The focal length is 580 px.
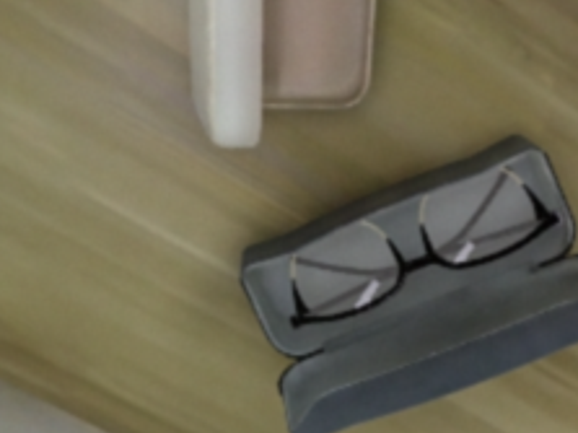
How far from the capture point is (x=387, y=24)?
0.27 metres

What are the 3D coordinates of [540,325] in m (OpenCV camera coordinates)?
(0.098, 0.039, 0.245)

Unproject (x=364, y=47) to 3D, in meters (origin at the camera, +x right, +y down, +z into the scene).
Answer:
(0.035, -0.083, 0.270)

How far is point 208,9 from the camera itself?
192mm

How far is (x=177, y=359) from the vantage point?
35.6 cm

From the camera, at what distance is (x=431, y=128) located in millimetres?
295

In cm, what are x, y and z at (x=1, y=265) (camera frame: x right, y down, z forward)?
(-15.8, 2.3, 32.5)

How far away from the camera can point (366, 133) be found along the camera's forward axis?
0.29m

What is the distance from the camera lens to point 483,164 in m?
0.29

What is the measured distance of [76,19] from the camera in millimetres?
264

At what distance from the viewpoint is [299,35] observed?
0.881ft

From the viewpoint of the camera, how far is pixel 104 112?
286 millimetres
